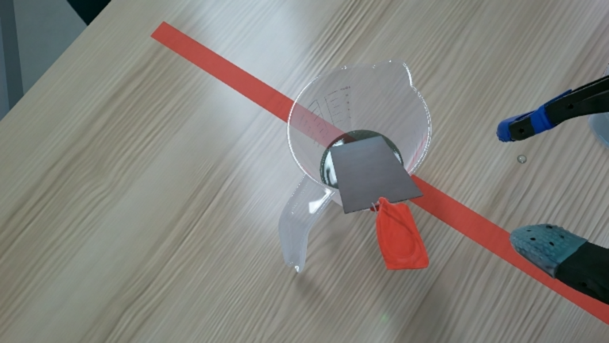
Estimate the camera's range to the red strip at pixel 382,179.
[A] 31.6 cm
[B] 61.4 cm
A
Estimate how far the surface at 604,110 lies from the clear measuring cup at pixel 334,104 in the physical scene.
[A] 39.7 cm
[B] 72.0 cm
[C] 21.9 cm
C
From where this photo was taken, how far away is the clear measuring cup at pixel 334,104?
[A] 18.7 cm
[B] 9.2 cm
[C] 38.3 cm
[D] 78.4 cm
C
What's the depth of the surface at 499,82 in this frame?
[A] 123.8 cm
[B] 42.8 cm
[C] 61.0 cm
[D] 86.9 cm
B
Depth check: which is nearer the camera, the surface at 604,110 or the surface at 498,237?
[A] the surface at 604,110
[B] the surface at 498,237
A
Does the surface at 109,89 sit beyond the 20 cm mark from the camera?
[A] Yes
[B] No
A
